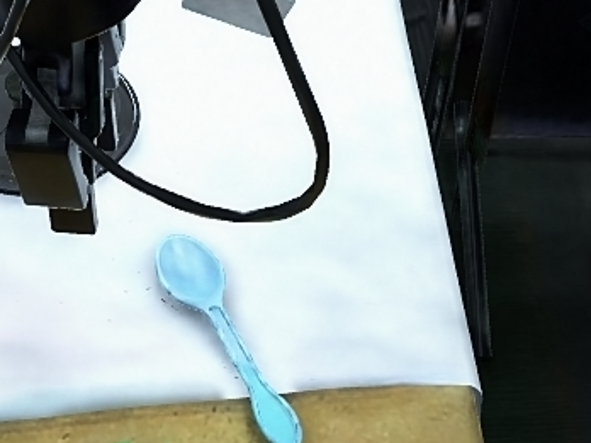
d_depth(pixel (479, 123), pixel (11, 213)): 0.85m
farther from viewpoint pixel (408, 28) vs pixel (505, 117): pixel (408, 28)
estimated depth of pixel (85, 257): 0.86m
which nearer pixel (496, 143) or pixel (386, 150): pixel (386, 150)
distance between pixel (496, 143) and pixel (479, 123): 0.24m
